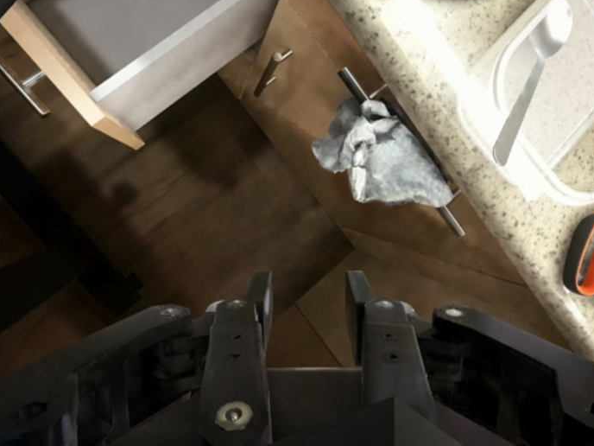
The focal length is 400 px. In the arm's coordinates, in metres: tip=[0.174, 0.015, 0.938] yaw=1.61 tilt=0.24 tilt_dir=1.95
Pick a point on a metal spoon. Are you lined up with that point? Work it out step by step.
Metal spoon: at (554, 40)
Where the gripper would land: (223, 199)
Error right in the image ≈ 0.233 m
Error up in the image ≈ 0.160 m
Image right, in the arm's axes = (cos(yaw), sin(yaw)) = (cos(1.61), sin(1.61)) = (-0.039, 0.999)
Image up, in the arm's axes = (-sin(yaw), cos(yaw)) = (-0.999, -0.039)
Move = error right * image right + error up * image up = 0.233 * (-0.039, 0.999) + 0.160 * (-0.999, -0.039) = (-0.169, 0.227) m
Target = tip + move = (0.174, 0.015) + (-0.169, 0.227) = (0.005, 0.242) m
Length of the move = sqrt((-0.169)^2 + 0.227^2) = 0.283 m
Lined up (within 0.02 m)? 0.283 >= 0.02, so no
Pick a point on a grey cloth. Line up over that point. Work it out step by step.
Grey cloth: at (385, 174)
Where the gripper would land: (223, 199)
Error right in the image ≈ 0.129 m
Error up in the image ≈ 0.054 m
Image right, in the arm's axes = (cos(yaw), sin(yaw)) = (cos(1.61), sin(1.61)) = (-0.039, 0.999)
Image up, in the arm's axes = (-sin(yaw), cos(yaw)) = (-0.999, -0.039)
Move = error right * image right + error up * image up = 0.129 * (-0.039, 0.999) + 0.054 * (-0.999, -0.039) = (-0.059, 0.127) m
Target = tip + move = (0.174, 0.015) + (-0.059, 0.127) = (0.115, 0.142) m
Length of the move = sqrt((-0.059)^2 + 0.127^2) = 0.140 m
Lined up already (within 0.02 m)? 0.140 >= 0.02, so no
